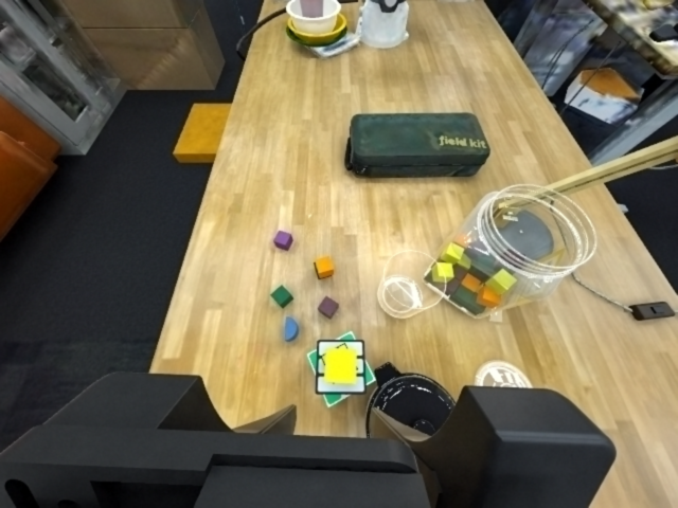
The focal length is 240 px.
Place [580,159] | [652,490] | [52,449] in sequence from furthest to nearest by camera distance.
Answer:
[580,159] → [652,490] → [52,449]

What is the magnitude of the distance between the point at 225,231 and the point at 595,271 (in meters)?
0.723

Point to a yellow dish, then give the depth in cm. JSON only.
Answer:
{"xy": [338, 25], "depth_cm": 78.9}

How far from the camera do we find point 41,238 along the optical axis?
1278 millimetres

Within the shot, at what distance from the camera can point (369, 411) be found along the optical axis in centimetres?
30.3

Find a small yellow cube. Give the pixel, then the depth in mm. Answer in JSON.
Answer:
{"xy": [345, 368], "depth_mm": 192}

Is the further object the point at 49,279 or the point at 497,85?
the point at 49,279

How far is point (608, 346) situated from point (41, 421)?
1.761 m

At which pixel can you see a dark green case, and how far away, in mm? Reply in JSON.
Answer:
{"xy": [441, 137], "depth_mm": 506}

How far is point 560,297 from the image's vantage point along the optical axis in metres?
0.424

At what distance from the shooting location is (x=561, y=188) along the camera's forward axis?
0.370m

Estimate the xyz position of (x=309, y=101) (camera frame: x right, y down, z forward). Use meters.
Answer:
(-0.083, -0.434, 0.671)

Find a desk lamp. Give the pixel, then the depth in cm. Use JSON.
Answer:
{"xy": [670, 148], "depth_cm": 29.0}

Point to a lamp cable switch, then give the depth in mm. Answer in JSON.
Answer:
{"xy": [637, 310], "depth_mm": 401}

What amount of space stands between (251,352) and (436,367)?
297mm

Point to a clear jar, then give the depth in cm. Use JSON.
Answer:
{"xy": [485, 249], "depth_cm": 28.3}

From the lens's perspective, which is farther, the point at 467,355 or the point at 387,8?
the point at 387,8

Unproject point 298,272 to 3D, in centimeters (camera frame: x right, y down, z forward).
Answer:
(-7.6, 3.5, 44.4)

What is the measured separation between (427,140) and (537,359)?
1.470 ft

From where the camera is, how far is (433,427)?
0.926 feet

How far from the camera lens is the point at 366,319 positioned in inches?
16.01

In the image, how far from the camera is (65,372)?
0.998 meters

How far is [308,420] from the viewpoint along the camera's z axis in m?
0.343
